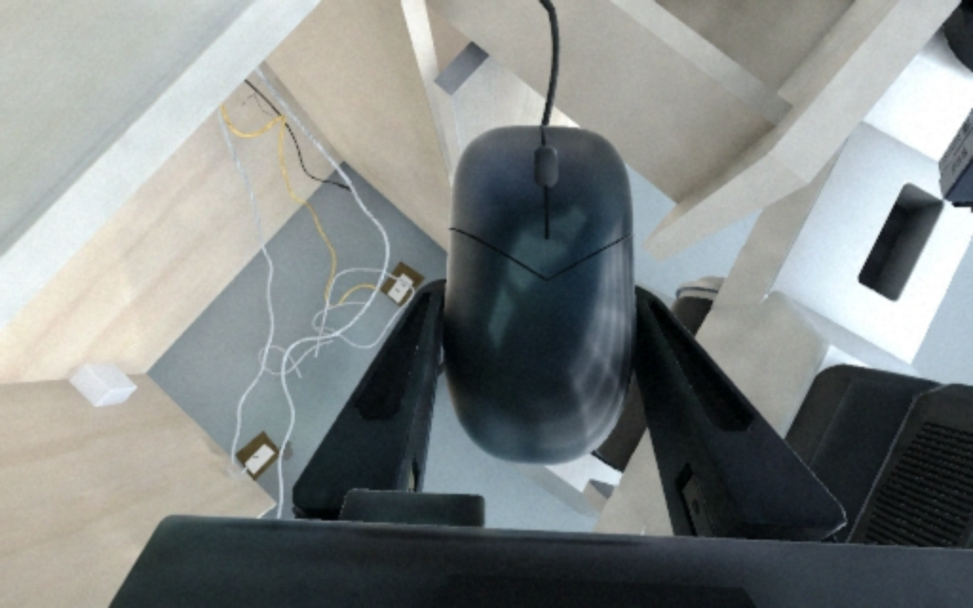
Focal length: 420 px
> need width of the black computer mouse at (515,346)
Options: 5.7 inches | 3.3 inches | 1.1 inches | 1.9 inches
1.9 inches
> Report the longest visible dimension of the black computer mouse at (515,346).
Options: 27.3 inches | 14.0 inches | 7.2 inches | 3.7 inches
3.7 inches
